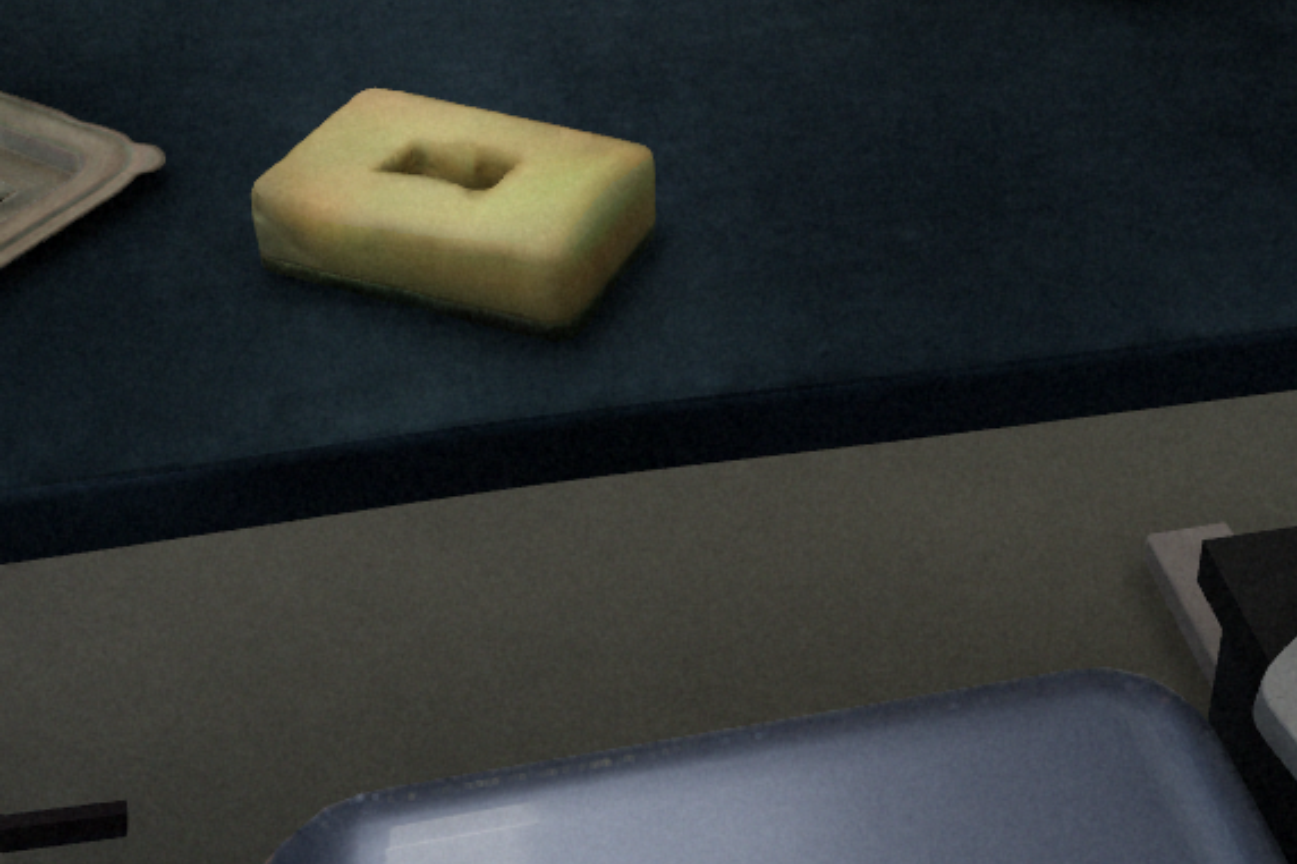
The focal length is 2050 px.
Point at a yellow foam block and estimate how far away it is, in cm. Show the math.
Location: (379, 214)
Endpoints: (274, 165), (639, 253)
Span in the image = √((639 − 274)² + (253 − 165)²) = 375 px
Physical span ≈ 12.0 cm
Distance = focal length × physical span / span in the image = 2050 × 12.0 / 375 = 65.6 cm
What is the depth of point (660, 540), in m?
1.652
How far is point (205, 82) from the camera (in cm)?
76.4
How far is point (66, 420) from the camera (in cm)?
59.5
